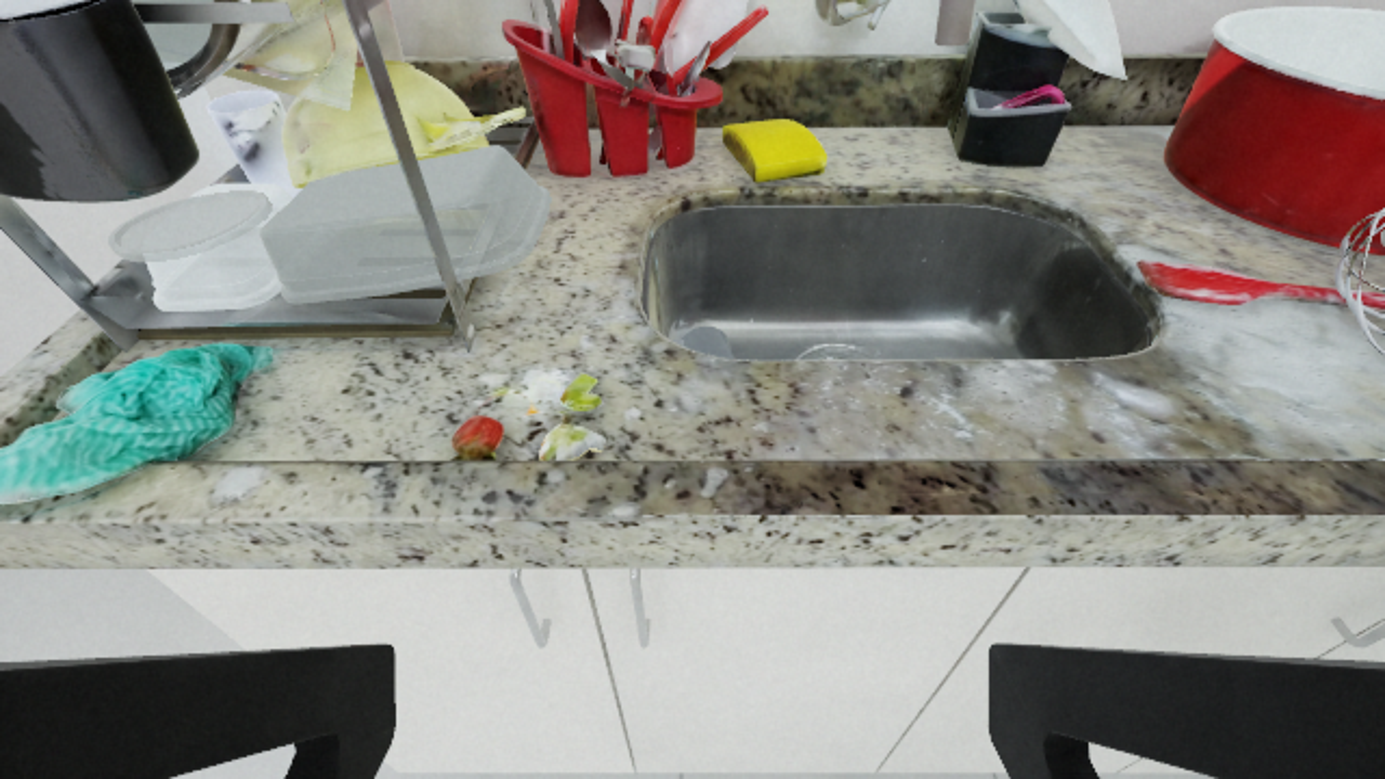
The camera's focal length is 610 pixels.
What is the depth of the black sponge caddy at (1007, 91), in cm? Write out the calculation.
Physical size ~ 12.5 cm
Endpoints: (961, 79), (1070, 109)
Apparent size = sqrt((1070 - 961)**2 + (109 - 79)**2) = 113 px
Distance = focal length * physical size / apparent size = 610 * 12.5 / 113 = 67.5 cm
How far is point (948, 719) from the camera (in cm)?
73.9
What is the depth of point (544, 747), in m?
0.820
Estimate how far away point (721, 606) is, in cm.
53.5
